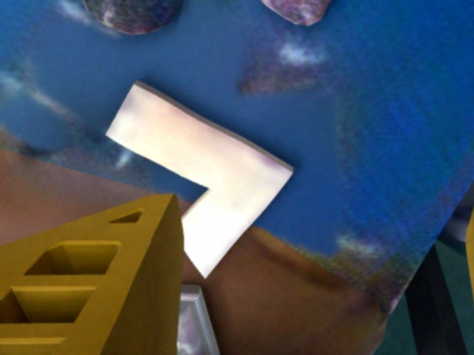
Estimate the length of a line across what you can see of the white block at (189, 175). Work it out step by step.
Real span ≈ 7.5 cm
Opposite edges: (115, 116), (250, 224)
Span in pixels = sqrt((250 - 115)^2 + (224 - 116)^2) = 173 px
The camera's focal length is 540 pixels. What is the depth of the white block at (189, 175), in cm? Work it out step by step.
Distance from the camera = focal length * real span / span in pixels = 540 * 7.5 / 173 = 23.4 cm
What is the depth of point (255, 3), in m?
0.200
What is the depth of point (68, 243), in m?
0.080
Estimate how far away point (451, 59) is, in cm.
20.9
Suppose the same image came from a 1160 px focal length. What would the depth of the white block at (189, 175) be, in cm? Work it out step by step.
Distance from the camera = focal length * real span / span in pixels = 1160 * 7.5 / 173 = 50.3 cm
